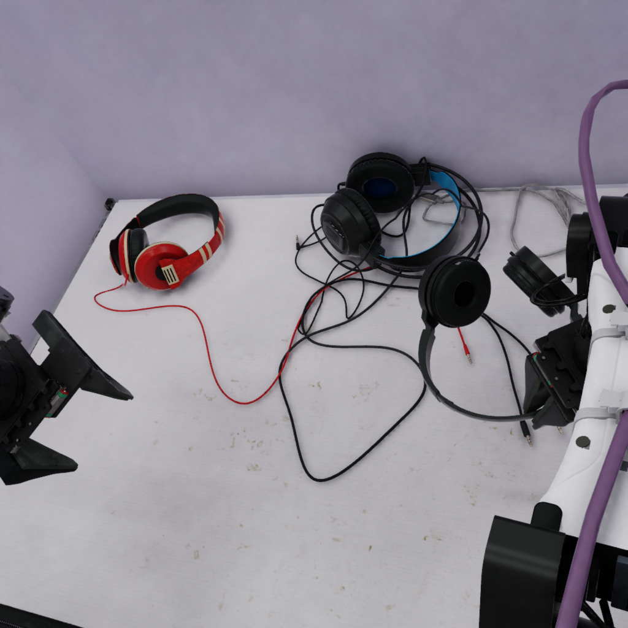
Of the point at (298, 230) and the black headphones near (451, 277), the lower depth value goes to the black headphones near (451, 277).
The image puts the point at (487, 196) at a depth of 101cm.
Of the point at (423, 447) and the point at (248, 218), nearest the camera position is the point at (423, 447).
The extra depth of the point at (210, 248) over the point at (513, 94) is 21cm.
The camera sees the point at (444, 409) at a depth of 83cm.
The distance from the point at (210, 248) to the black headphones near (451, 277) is 52cm.
